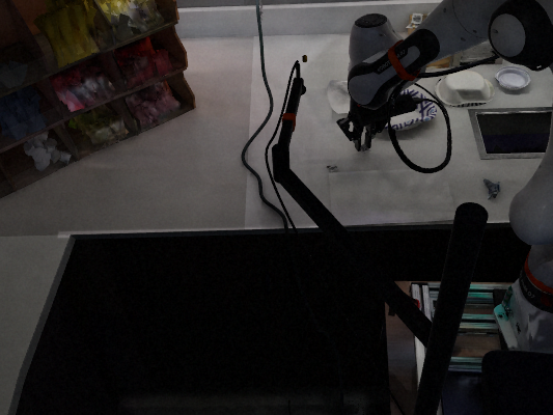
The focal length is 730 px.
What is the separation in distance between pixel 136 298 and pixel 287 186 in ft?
2.37

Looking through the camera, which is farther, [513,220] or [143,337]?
[143,337]

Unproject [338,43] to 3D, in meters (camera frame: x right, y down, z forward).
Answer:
(0.181, -0.478, 2.112)

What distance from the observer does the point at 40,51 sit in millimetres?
1579

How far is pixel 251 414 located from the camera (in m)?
2.26

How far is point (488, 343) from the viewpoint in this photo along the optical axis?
153.1 centimetres

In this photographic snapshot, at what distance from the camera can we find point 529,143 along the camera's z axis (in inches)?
87.43

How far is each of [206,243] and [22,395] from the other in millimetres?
521

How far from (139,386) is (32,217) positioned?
2.469 feet

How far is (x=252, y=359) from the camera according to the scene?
2.09 meters

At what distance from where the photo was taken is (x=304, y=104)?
193.1 cm

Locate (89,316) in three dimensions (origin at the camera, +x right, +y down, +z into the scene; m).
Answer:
(-0.496, 0.291, 1.920)

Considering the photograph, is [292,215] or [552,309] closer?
[552,309]

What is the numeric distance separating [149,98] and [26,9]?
1.232 feet

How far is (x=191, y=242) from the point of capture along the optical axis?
1.70m

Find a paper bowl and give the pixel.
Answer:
(466, 84)

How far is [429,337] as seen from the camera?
1.08m

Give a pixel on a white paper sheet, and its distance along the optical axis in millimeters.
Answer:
(374,192), 1702 millimeters

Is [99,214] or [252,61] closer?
[99,214]
